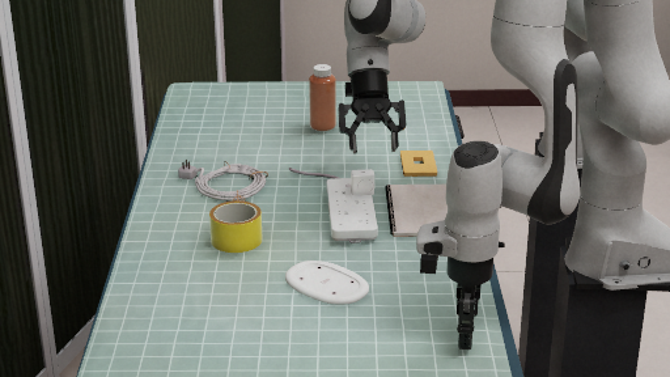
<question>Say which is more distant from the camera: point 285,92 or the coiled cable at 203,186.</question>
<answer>The farther one is point 285,92.</answer>
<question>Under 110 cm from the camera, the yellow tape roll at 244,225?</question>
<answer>no</answer>
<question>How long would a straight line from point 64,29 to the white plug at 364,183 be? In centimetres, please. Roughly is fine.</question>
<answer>96 cm or so.</answer>
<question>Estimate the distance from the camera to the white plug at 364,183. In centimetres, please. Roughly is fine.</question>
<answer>Looks like 236 cm.</answer>
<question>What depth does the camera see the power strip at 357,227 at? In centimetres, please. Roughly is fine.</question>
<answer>About 225 cm from the camera.</answer>
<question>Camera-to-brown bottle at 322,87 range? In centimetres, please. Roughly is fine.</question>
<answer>267 cm from the camera.</answer>
